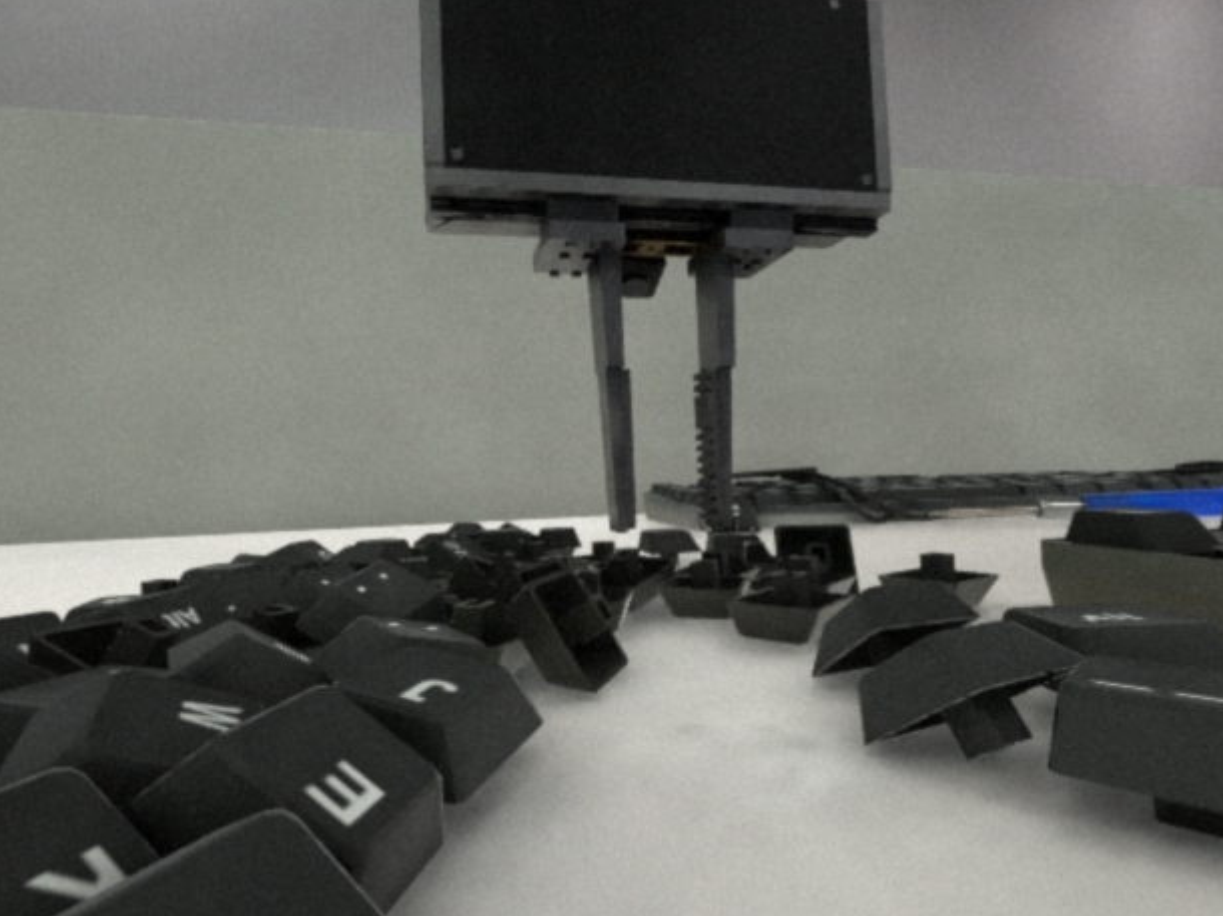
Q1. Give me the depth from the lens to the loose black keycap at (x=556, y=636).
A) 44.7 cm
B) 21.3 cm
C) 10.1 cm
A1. C

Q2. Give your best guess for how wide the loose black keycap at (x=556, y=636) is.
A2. 1.5 cm.

